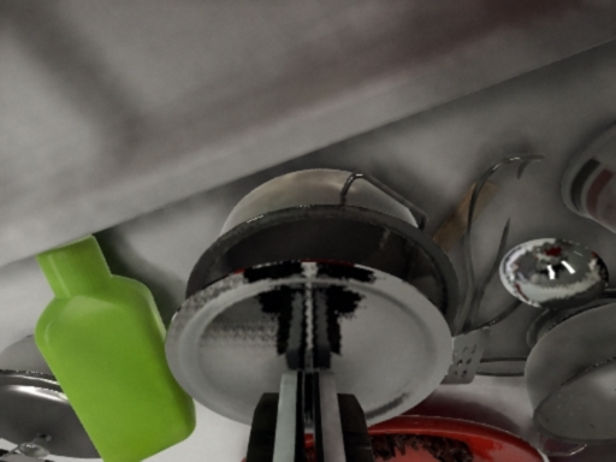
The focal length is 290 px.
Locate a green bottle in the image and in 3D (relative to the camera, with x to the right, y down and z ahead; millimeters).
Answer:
(86, 335), at (-91, 43, 120)

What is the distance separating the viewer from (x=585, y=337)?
0.124m

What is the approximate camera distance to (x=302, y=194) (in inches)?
3.65

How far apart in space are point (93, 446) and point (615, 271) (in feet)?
0.983

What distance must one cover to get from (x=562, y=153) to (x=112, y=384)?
0.677 ft

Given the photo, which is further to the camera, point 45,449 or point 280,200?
point 45,449

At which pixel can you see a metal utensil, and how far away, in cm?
(472, 337), 15.5 cm

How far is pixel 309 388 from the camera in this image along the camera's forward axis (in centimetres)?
8.8

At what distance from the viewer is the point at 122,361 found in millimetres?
128

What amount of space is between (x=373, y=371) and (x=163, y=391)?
103 millimetres

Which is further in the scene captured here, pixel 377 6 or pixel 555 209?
pixel 555 209

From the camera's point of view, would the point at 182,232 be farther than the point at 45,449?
No

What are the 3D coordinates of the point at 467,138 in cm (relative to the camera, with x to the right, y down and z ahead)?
(5.8, -3.3, 10.6)

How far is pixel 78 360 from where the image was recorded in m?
0.121

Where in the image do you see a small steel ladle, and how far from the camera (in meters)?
(549, 283), 0.121 meters

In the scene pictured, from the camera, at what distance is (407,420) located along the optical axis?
0.182 metres

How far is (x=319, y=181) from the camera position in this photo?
0.324 ft

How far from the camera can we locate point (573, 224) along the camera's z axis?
0.127 metres

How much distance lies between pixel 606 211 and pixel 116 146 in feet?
0.549

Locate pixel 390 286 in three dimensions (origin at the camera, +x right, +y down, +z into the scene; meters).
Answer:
(0.023, 0.015, 0.080)

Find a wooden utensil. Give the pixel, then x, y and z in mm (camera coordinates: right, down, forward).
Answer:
(451,235), at (62, 2, 125)
